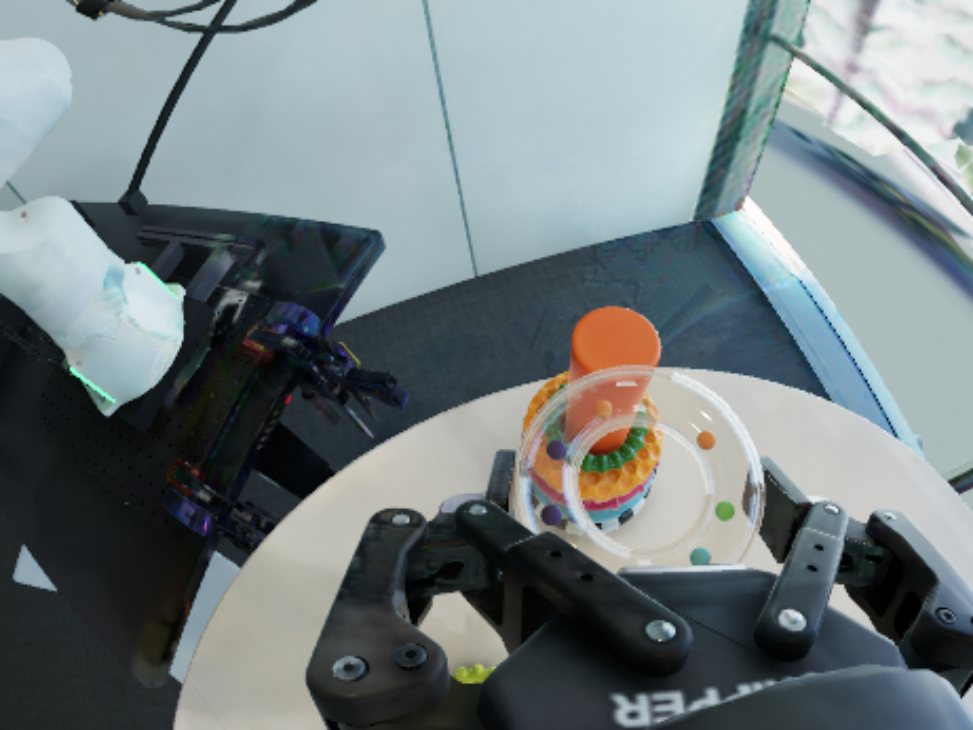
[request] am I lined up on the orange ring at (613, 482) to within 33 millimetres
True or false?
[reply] False
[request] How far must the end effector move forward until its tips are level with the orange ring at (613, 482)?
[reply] 89 millimetres more.
